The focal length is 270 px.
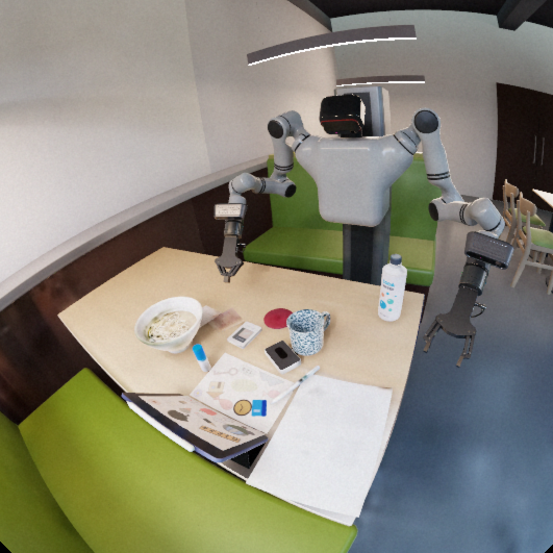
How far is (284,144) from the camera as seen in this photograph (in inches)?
31.97

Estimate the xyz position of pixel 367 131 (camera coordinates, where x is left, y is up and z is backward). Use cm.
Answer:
(-29.8, 47.3, -75.7)

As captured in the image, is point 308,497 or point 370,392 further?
point 370,392

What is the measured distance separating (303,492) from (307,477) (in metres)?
0.030

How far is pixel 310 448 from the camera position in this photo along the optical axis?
1.454 ft

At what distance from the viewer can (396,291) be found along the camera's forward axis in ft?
2.141

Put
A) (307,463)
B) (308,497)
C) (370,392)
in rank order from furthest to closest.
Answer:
(370,392) → (307,463) → (308,497)

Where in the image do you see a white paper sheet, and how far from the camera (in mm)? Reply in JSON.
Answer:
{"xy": [323, 453], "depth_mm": 429}

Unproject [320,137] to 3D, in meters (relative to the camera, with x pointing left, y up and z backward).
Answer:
(-0.135, 0.426, -0.744)

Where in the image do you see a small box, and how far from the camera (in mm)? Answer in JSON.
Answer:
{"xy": [282, 354], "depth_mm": 650}

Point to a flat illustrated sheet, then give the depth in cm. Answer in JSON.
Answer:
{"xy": [241, 386], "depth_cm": 59.5}

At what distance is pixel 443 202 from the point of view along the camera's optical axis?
636mm

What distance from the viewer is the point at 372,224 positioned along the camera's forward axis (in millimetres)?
753

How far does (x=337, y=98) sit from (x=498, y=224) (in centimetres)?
50.3

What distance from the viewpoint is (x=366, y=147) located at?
63.8 centimetres

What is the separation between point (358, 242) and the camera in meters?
0.991

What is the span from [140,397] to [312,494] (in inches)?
14.66

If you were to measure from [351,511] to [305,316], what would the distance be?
473 mm

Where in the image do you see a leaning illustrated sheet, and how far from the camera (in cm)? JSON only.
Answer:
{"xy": [202, 418], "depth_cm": 46.9}

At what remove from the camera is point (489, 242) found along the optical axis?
14.41 inches

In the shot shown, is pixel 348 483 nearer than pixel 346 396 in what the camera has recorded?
Yes

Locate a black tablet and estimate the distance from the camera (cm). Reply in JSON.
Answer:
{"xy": [243, 455], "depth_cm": 40.9}
